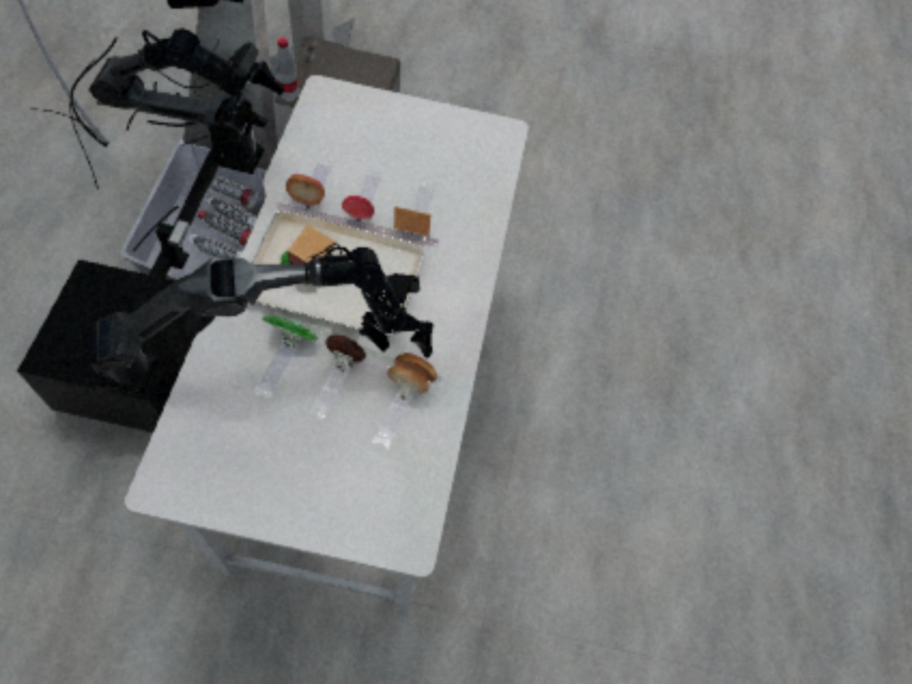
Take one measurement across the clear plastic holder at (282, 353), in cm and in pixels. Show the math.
Actual size ~ 14.4 cm
Edges: (262, 396), (292, 333)
Apparent size = sqrt((292 - 262)**2 + (396 - 333)**2) = 70 px
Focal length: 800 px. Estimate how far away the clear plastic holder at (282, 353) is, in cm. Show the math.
Distance = focal length * actual size / apparent size = 800 * 14.4 / 70 = 164.6 cm
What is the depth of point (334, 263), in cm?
146.7
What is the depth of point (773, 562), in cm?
236.1
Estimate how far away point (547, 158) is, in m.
3.081
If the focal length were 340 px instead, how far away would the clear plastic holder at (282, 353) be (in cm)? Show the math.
Distance = focal length * actual size / apparent size = 340 * 14.4 / 70 = 69.9 cm
